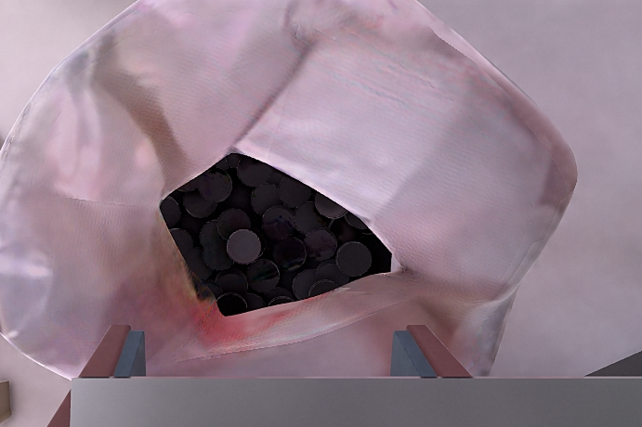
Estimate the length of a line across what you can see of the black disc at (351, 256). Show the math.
True size ≈ 3.5 cm
Opposite edges: (341, 246), (366, 271)
Size in the image = √((366 − 341)² + (271 − 246)²) = 35 px
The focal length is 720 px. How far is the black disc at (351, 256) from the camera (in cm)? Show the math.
Depth = focal length × true size ÷ size in the image = 720 × 3.5 ÷ 35 = 72.0 cm
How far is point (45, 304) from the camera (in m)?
0.436
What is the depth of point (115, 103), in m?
0.410
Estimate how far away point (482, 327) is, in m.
0.507
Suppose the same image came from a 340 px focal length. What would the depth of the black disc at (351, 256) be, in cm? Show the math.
Depth = focal length × true size ÷ size in the image = 340 × 3.5 ÷ 35 = 34.0 cm
